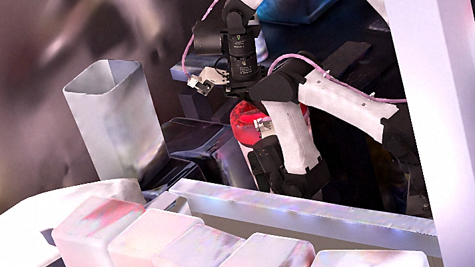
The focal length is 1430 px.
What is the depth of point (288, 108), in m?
2.799
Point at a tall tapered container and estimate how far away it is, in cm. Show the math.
Location: (109, 116)
Edges: (95, 62), (146, 183)
Apparent span = sqrt((146 - 95)**2 + (183 - 62)**2) = 131 px
True span ~ 29.3 cm
Distance from the camera = focal length * true span / apparent span = 1430 * 29.3 / 131 = 319.8 cm
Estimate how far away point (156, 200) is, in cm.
272.3
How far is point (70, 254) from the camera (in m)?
2.472
